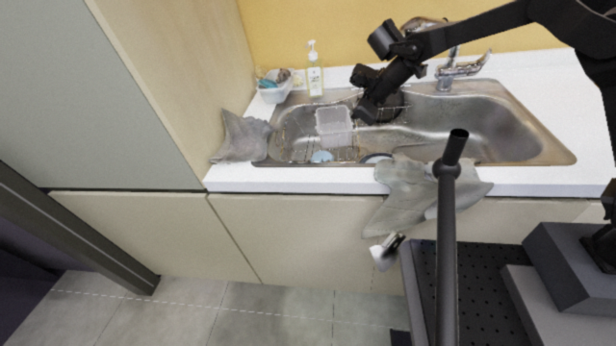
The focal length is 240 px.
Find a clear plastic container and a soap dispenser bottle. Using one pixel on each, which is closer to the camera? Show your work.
Clear plastic container: pixel (337, 141), depth ≈ 84.7 cm
Soap dispenser bottle: pixel (313, 86), depth ≈ 93.3 cm
Depths: 84.7 < 93.3
Answer: clear plastic container
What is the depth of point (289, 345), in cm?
109.0
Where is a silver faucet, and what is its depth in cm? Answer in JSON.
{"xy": [448, 69], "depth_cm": 83.4}
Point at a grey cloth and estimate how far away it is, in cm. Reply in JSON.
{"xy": [236, 147], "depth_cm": 77.7}
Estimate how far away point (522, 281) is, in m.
0.47
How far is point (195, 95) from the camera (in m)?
0.66
